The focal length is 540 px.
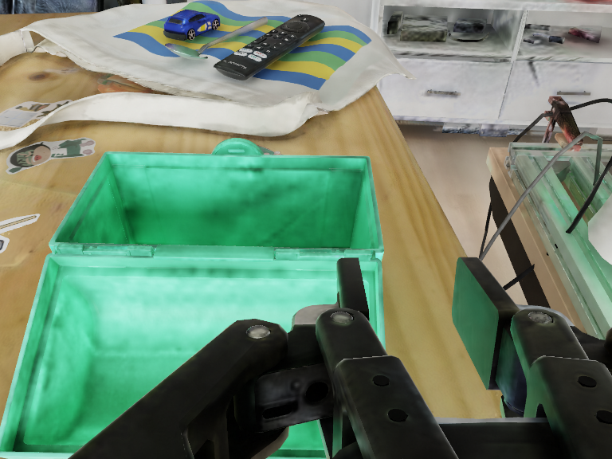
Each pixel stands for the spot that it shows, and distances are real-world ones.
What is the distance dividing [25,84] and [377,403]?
1.678ft

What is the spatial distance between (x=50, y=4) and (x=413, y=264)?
2.348 feet

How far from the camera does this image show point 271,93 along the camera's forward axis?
18.44 inches

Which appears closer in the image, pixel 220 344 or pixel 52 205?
pixel 220 344

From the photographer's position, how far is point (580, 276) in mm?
560

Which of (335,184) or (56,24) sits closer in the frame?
(335,184)

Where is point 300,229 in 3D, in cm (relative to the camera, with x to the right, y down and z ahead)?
(-0.3, 0.0, 30.1)

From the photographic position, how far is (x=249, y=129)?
41.5 cm

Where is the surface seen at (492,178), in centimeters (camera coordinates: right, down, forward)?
(29.3, -8.0, 85.0)

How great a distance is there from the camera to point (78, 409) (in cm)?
22.0

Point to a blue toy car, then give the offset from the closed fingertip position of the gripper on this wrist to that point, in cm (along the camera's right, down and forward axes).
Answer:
[190,28], offset (-15.1, -22.7, 39.6)

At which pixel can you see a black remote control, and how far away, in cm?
(276, 49), 51.6 cm

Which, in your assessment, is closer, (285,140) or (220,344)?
(220,344)

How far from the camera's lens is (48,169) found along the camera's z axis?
37.8 cm

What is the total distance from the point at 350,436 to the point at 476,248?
5.869ft

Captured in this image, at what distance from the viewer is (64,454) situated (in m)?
0.18

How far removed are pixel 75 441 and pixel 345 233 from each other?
16.7 centimetres

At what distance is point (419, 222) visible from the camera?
1.096 ft

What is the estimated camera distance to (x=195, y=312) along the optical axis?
0.24 m
